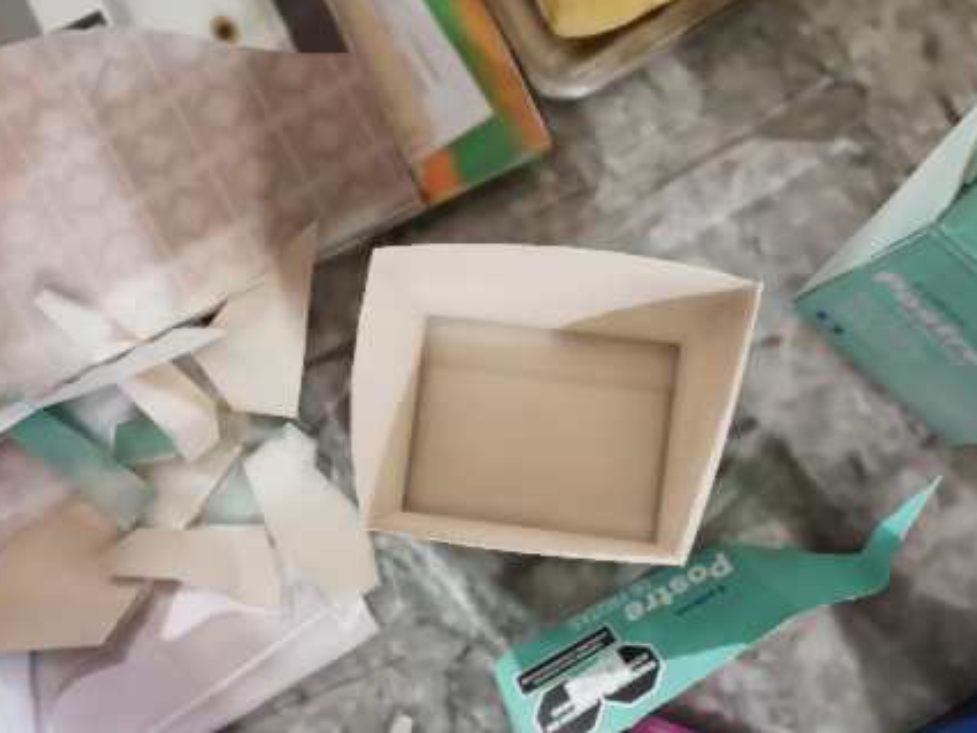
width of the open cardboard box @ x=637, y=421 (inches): 4.6
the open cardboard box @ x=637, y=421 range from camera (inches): 14.2
